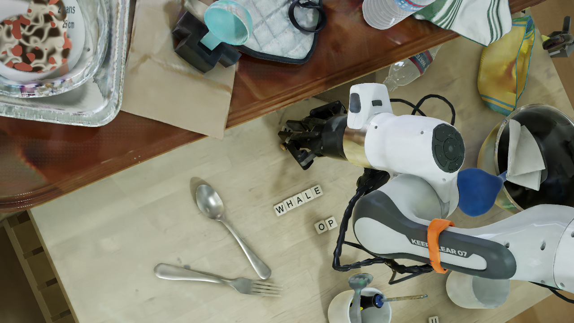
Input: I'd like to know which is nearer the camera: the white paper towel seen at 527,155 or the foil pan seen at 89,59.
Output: the foil pan
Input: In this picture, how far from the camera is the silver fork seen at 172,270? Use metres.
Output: ~1.55 metres
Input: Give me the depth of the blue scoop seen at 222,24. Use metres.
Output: ~1.39 metres
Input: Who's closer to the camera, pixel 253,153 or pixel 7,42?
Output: pixel 7,42
